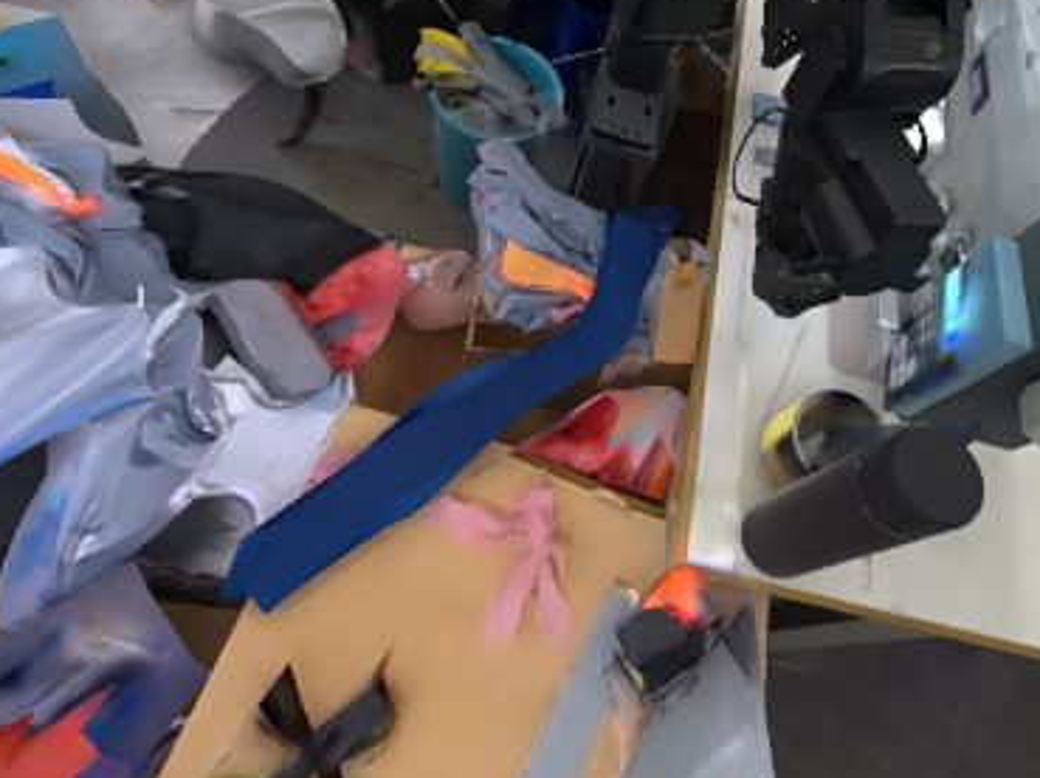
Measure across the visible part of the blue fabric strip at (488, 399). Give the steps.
True size: about 44.6 cm
Opposite edges: (262, 608), (648, 253)
Size in pixels = sqrt((648 - 262)^2 + (608 - 253)^2) = 524 px
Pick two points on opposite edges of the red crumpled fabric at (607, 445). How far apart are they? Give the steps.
True size: about 13.3 cm
Opposite edges: (538, 436), (681, 455)
Size in pixels = sqrt((681 - 538)^2 + (455 - 436)^2) = 144 px
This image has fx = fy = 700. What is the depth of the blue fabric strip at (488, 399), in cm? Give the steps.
Distance = focal length * true size / size in pixels = 700 * 44.6 / 524 = 59.6 cm
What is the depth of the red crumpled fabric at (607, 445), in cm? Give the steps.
Distance = focal length * true size / size in pixels = 700 * 13.3 / 144 = 64.7 cm
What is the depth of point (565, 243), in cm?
67.9
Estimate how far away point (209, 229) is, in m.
0.74
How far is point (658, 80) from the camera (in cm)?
73.7
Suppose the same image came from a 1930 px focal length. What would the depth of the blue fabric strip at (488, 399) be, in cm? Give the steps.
Distance = focal length * true size / size in pixels = 1930 * 44.6 / 524 = 164.3 cm
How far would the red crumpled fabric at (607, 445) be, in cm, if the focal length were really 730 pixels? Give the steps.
Distance = focal length * true size / size in pixels = 730 * 13.3 / 144 = 67.4 cm
